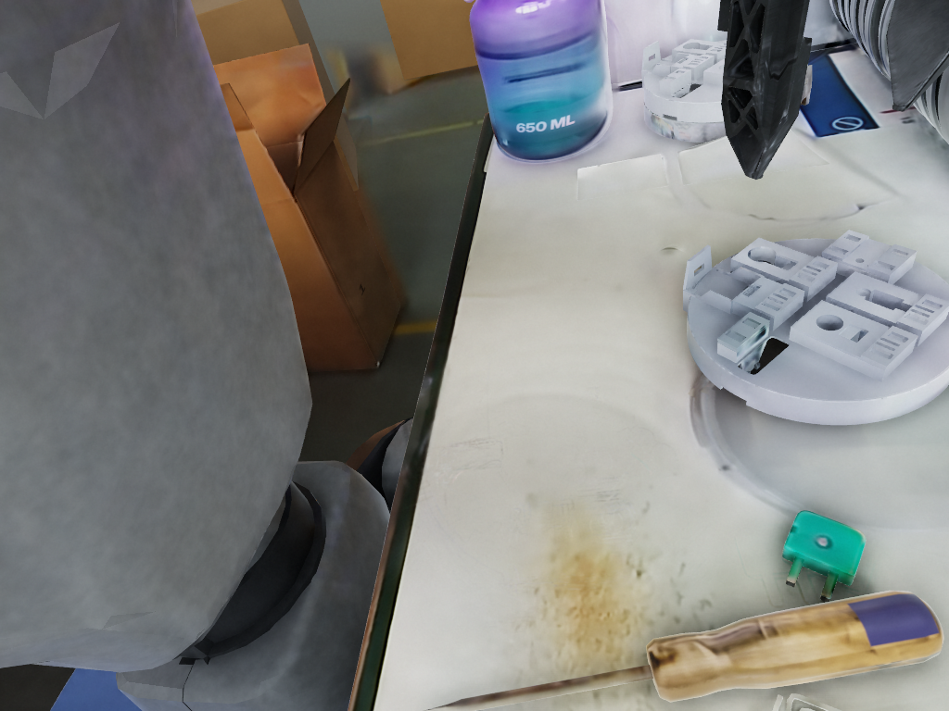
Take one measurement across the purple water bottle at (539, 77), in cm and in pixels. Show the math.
Physical size ≈ 8.7 cm
Edge pixels: (482, 82), (609, 72)
Apparent size = √((609 − 482)² + (82 − 72)²) = 127 px
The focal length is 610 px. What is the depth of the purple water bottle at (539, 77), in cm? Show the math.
Depth = focal length × physical size / apparent size = 610 × 8.7 / 127 = 41.8 cm
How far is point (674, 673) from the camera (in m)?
0.17
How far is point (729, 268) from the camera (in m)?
0.29
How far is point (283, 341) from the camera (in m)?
0.25
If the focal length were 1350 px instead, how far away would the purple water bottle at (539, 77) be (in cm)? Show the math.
Depth = focal length × physical size / apparent size = 1350 × 8.7 / 127 = 92.5 cm
